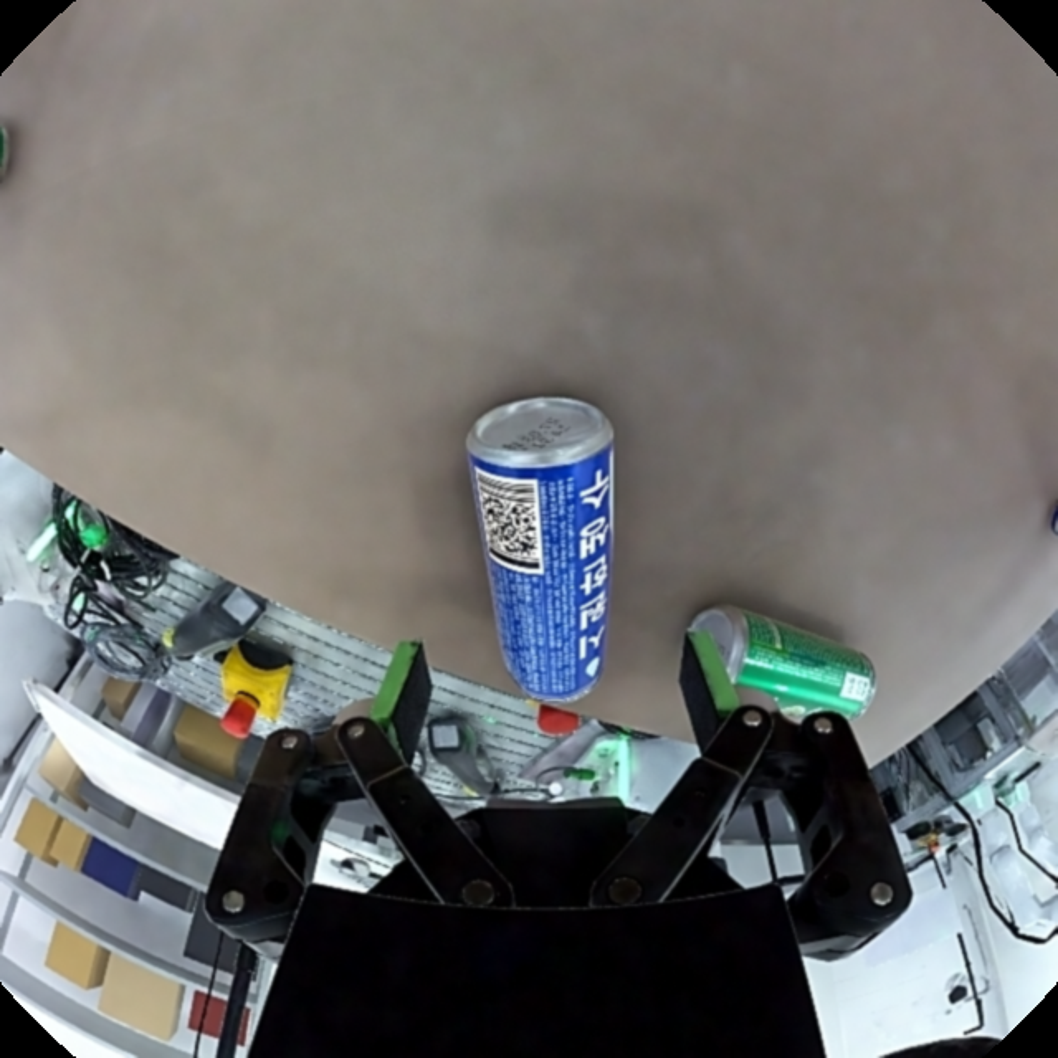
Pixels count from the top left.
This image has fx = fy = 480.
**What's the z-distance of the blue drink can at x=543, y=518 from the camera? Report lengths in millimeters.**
158 millimeters

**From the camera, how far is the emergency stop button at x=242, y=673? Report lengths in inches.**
17.1 inches

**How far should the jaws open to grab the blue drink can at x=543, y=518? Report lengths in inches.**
1.9 inches

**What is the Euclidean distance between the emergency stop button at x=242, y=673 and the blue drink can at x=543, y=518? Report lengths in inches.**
17.5 inches

